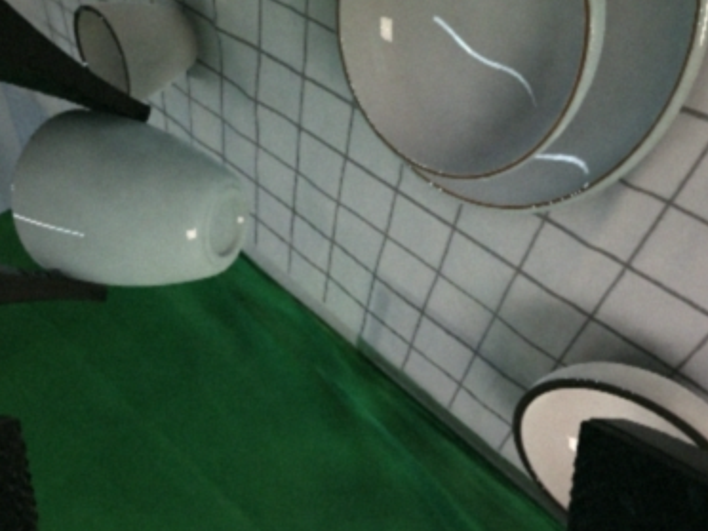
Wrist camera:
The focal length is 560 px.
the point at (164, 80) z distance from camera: 17 inches
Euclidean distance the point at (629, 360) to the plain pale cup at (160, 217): 10 inches
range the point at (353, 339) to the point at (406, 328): 3 inches
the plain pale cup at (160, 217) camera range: 8 inches
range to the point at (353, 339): 19 inches
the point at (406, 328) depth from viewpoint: 17 inches
